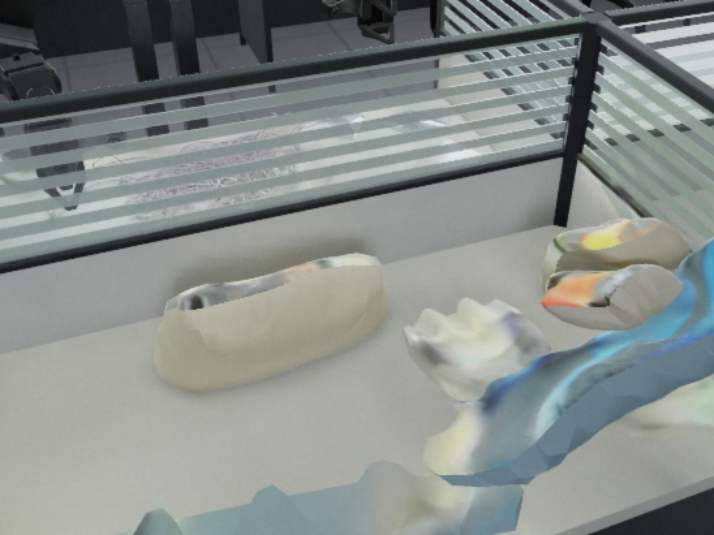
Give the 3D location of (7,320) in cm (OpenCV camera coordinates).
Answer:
(-45.3, 6.9, 109.7)

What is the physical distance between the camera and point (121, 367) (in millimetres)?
1100

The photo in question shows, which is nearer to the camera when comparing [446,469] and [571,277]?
[446,469]

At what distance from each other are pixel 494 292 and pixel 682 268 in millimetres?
283

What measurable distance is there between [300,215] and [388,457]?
36.4 centimetres

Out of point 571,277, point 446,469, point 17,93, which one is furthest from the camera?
point 17,93

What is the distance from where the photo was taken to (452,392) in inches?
38.52

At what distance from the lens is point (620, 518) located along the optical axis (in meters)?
0.92

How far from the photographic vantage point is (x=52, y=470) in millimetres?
974

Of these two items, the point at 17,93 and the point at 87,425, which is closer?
the point at 87,425

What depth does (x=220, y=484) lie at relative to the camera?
95.2cm

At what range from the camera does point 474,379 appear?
995mm

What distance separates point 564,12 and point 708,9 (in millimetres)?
212

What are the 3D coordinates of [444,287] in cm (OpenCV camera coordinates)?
(13.0, 2.9, 121.7)

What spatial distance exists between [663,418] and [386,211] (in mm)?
470

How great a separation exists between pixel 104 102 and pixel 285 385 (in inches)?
16.20

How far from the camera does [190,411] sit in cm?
103.8

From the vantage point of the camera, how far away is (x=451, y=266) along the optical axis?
1.25 meters

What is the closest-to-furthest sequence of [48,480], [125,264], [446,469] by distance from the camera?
[446,469]
[48,480]
[125,264]

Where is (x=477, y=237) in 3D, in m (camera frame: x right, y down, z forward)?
(0.191, -0.047, 1.296)

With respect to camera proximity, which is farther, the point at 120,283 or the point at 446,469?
the point at 120,283

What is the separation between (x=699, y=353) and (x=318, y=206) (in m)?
0.53

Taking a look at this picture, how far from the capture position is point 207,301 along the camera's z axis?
38.03 inches
